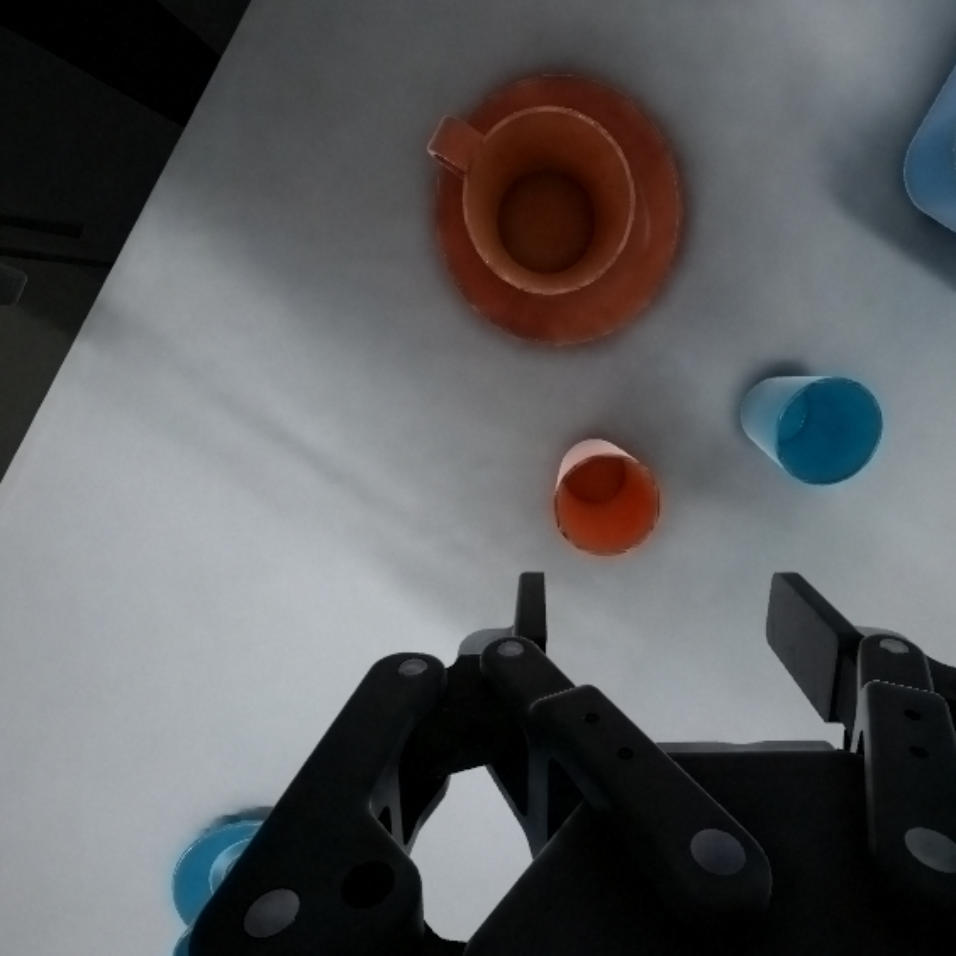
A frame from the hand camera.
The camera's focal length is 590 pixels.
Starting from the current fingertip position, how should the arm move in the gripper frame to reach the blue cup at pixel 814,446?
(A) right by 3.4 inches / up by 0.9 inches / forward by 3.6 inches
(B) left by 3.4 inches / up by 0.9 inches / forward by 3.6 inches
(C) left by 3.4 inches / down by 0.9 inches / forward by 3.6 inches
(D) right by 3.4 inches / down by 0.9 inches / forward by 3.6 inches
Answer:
A
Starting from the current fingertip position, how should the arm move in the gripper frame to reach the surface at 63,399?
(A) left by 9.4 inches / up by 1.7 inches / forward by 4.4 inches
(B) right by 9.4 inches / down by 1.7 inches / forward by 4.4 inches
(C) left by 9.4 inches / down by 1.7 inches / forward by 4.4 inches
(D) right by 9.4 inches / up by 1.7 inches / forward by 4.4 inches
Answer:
A
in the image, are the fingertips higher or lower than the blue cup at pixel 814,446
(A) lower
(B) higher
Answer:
A
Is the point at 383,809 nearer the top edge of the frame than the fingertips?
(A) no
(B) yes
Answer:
A
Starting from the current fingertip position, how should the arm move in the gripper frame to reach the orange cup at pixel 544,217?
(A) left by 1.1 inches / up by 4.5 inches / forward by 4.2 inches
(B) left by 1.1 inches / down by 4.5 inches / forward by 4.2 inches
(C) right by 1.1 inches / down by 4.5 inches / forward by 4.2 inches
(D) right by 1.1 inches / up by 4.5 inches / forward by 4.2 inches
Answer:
A
